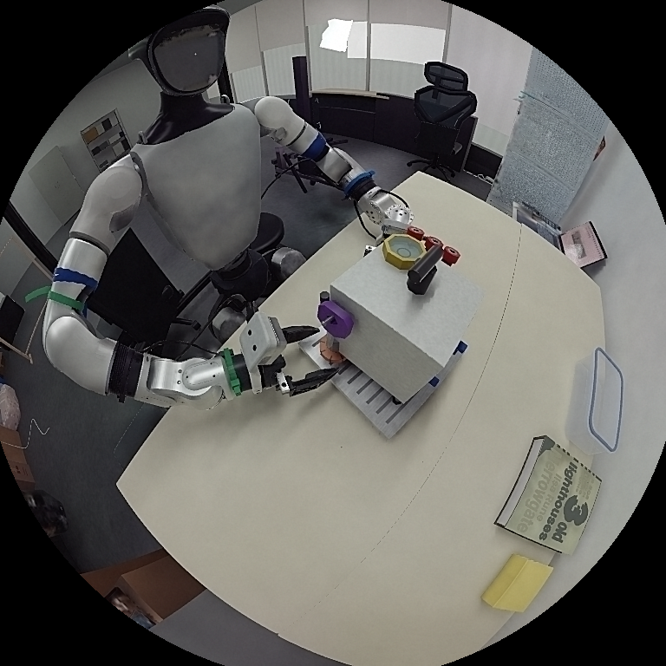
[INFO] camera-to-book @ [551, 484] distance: 22.3 cm.
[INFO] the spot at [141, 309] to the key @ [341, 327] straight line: 106.1 cm.
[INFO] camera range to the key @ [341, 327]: 24.1 cm.
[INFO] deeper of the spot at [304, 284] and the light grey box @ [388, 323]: The spot at [304, 284].
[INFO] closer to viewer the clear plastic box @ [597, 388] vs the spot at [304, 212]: The clear plastic box @ [597, 388].
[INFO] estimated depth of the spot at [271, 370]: 28.3 cm.
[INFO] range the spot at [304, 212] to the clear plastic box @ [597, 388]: 199.0 cm.
